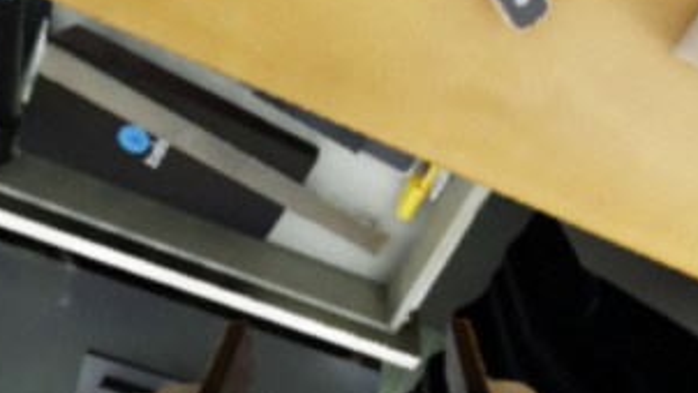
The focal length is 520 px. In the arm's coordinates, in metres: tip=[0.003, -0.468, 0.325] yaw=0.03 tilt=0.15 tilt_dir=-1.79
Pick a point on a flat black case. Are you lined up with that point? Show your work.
Flat black case: pixel (125, 54)
Going straight down, the gripper lands at: (375, 96)
Offset right in the image ≈ -0.192 m
Offset up in the image ≈ 0.027 m
Image right, in the arm's axes = (cos(yaw), sin(yaw)) = (cos(0.03), sin(0.03)) = (1.000, 0.030)
Image up, in the arm's axes = (-sin(yaw), cos(yaw)) = (-0.030, 1.000)
Move = offset right × image right + offset up × image up = -0.192 × (1.000, 0.030) + 0.027 × (-0.030, 1.000) = (-0.193, 0.021) m
Target = tip + move = (0.003, -0.468) + (-0.193, 0.021) = (-0.190, -0.447) m
Distance to move = √((-0.193)² + 0.021²) = 0.194 m
Lined up (within 0.02 m)? 0.194 ≥ 0.02, so no
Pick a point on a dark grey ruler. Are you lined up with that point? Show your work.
Dark grey ruler: pixel (93, 89)
Going straight down, the gripper lands at: (375, 96)
Offset right in the image ≈ -0.209 m
Offset up in the image ≈ 0.008 m
Image right, in the arm's axes = (cos(yaw), sin(yaw)) = (cos(0.03), sin(0.03)) = (1.000, 0.030)
Image up, in the arm's axes = (-sin(yaw), cos(yaw)) = (-0.030, 1.000)
Move = offset right × image right + offset up × image up = -0.209 × (1.000, 0.030) + 0.008 × (-0.030, 1.000) = (-0.209, 0.002) m
Target = tip + move = (0.003, -0.468) + (-0.209, 0.002) = (-0.206, -0.466) m
Distance to move = √((-0.209)² + 0.002²) = 0.209 m
Lined up (within 0.02 m)? 0.209 ≥ 0.02, so no
